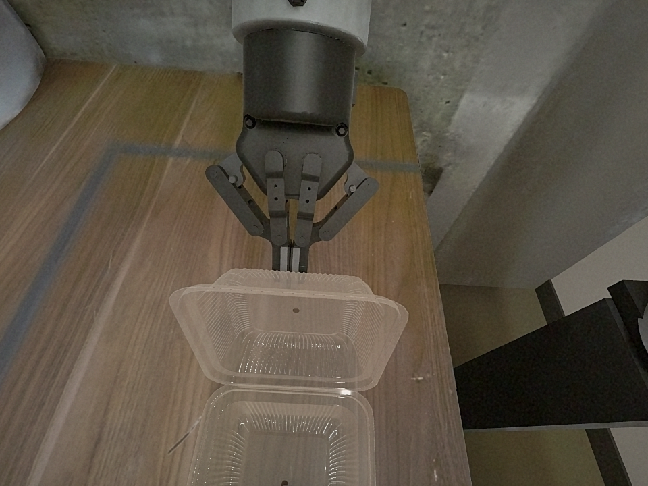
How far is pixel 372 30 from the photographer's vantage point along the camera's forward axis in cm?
54.3

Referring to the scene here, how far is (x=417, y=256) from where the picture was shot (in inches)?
16.64

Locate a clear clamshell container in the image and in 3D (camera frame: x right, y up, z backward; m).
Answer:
(305, 394), at (-0.017, -0.143, -0.298)

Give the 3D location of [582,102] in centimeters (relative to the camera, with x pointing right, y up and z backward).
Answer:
(53.2, 28.9, -63.5)

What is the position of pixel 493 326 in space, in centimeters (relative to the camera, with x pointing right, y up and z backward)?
(69.6, -34.2, -127.7)

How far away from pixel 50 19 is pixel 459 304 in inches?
57.03

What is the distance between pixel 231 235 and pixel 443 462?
348 mm

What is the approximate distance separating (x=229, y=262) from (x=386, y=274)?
0.201 metres

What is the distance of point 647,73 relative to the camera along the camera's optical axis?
0.582 meters

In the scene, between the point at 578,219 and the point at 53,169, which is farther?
the point at 578,219

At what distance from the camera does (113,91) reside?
56.8 cm

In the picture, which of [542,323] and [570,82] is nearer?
[570,82]

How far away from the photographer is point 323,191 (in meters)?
0.229

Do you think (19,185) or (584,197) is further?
(584,197)

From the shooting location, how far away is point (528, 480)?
3.313ft

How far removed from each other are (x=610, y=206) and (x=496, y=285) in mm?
557

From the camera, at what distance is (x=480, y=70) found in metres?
0.591

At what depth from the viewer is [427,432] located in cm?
31.4
